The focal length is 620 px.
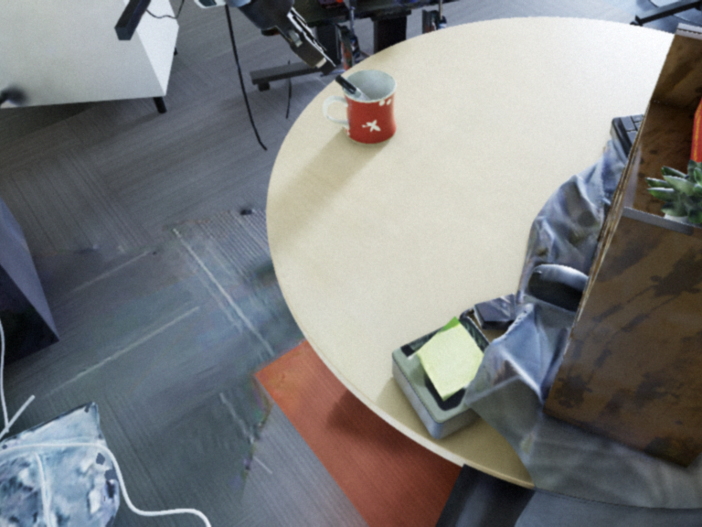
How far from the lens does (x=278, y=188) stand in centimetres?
103.3

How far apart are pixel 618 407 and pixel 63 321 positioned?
1.579 metres

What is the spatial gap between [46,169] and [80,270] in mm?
528

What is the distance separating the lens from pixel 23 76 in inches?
87.02

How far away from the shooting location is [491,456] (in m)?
0.723

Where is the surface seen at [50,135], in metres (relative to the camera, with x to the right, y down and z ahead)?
(-1.108, -0.472, 2.340)

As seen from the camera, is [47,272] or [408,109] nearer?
[408,109]

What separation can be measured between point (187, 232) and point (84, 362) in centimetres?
50.3

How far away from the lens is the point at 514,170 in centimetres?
103.0

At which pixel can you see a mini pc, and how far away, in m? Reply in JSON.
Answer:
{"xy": [441, 403], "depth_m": 0.716}

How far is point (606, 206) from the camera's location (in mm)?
948

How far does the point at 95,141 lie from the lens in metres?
2.305

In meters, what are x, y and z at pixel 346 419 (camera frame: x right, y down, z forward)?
(-0.009, 0.389, 1.545)

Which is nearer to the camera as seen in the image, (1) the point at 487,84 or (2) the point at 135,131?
(1) the point at 487,84

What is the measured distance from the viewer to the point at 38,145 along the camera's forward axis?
2.310 metres

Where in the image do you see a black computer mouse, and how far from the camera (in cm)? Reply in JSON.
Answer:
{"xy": [556, 289], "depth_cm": 83.5}

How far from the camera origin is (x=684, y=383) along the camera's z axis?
1.946 ft

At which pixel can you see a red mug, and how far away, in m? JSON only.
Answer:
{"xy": [368, 123], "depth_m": 1.057}

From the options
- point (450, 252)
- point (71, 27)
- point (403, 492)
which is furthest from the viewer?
point (71, 27)

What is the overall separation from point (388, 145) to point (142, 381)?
983 millimetres
